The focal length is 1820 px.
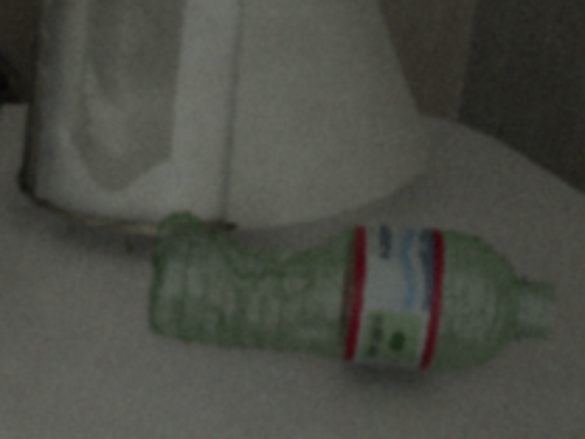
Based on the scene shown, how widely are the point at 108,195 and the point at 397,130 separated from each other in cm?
17.3

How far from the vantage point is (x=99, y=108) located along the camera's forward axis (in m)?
0.91

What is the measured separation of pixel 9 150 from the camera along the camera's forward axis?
106.2 centimetres

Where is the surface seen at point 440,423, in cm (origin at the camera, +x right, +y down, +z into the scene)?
(6.2, 8.6, 77.4)

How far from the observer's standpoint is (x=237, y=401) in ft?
2.52

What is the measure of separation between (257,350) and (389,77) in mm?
228

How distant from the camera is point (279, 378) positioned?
79.7cm

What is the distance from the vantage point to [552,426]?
0.79 metres

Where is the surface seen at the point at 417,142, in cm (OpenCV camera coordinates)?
(6.9, -4.3, 102.2)

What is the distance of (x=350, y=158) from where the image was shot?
96.5 cm

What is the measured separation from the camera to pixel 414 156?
1.01 meters

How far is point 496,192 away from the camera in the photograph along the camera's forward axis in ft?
3.60

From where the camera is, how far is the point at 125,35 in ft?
2.92

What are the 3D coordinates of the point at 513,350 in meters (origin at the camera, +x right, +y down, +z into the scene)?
(0.103, 0.061, 0.862)

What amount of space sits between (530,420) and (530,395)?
2.7 centimetres
